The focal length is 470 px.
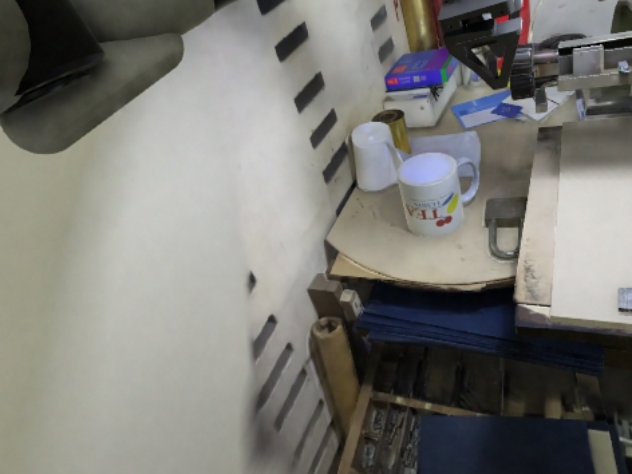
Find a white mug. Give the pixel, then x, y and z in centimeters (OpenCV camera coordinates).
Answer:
(431, 177), at (16.2, -8.3, 64.2)

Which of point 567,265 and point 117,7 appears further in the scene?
point 567,265

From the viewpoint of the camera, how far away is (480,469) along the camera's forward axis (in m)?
0.645

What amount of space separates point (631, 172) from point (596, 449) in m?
0.369

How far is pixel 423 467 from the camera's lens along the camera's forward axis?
671 mm

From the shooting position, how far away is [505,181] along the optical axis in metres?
0.739

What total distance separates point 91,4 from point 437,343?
55.4 cm

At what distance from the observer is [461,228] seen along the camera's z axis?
689mm

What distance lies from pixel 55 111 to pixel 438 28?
971mm

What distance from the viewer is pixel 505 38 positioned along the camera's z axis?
405mm

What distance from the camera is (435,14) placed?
99.7cm

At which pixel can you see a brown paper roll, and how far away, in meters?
(343, 382), 0.741 meters

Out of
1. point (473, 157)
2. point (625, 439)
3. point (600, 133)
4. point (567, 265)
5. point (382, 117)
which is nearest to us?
point (567, 265)

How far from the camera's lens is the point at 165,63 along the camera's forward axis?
0.270 metres

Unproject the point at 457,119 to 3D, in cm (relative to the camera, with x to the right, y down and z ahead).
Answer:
(28.7, -23.7, 92.4)

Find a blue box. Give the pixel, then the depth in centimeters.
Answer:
(441, 70), 88.6 centimeters

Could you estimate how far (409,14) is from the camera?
39.07 inches

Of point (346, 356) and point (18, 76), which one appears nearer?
point (18, 76)

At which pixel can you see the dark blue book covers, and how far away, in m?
(403,324), 0.666 m

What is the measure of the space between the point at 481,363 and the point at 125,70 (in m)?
0.691

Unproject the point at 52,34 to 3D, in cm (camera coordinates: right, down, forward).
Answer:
(-11.5, -8.9, 20.7)
